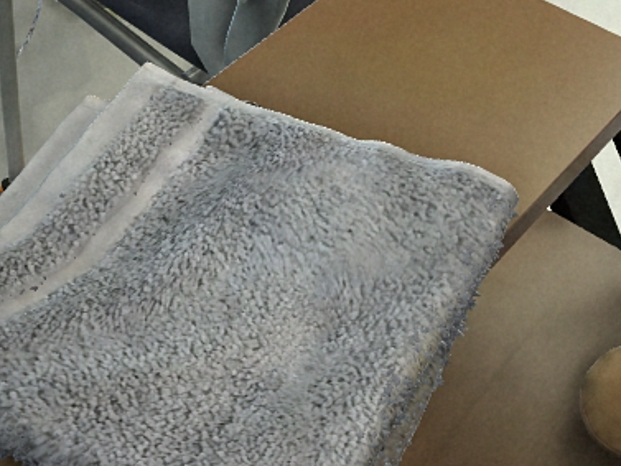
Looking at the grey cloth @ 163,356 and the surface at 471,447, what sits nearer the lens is the grey cloth @ 163,356.
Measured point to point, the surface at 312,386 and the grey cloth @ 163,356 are 5 cm apart.
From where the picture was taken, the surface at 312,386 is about 38 cm away.
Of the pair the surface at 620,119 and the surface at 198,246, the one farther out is the surface at 620,119.
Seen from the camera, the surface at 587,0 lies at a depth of 189 cm.
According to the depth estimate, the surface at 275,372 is 39 cm from the camera.
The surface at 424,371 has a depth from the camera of 39 cm.
